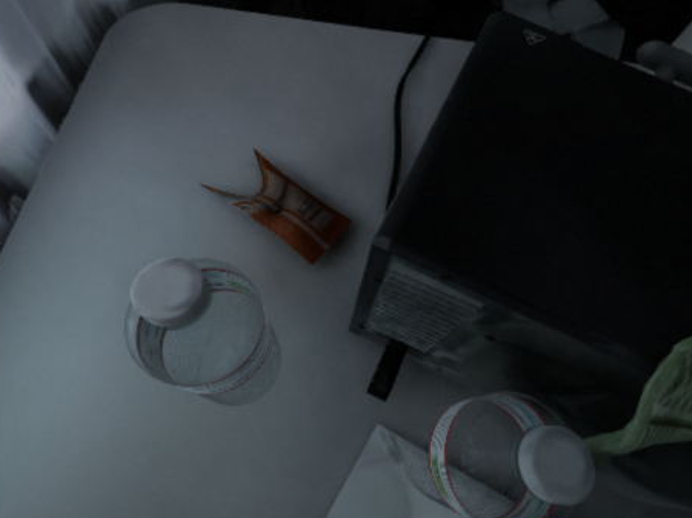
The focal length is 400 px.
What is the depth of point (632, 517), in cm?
33.0
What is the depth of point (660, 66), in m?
0.293
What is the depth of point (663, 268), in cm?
20.0
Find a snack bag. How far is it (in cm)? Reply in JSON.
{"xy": [282, 200], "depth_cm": 38.9}
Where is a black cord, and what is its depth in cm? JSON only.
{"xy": [425, 40], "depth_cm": 55.5}
